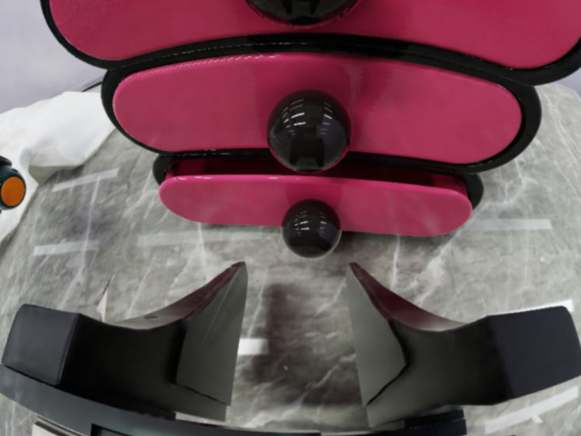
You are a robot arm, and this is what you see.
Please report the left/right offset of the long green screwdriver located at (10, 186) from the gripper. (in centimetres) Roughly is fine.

16 cm to the left

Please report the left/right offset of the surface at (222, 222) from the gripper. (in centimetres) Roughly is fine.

5 cm to the left

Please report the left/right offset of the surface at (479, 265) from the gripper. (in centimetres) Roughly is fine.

12 cm to the right

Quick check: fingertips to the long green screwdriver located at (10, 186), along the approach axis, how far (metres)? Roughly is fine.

roughly 0.01 m

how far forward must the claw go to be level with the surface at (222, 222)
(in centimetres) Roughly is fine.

roughly 4 cm

